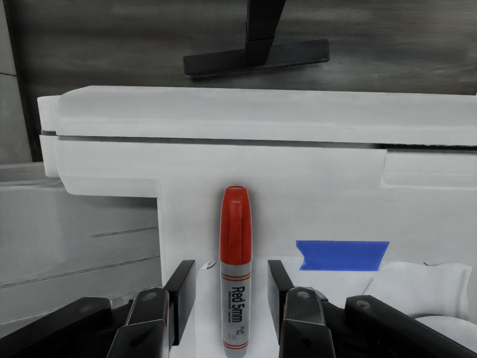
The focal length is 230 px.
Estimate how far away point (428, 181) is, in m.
0.166
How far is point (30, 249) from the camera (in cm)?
22.4
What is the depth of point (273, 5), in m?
0.489
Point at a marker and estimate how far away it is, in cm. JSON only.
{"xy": [235, 281], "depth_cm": 15.4}
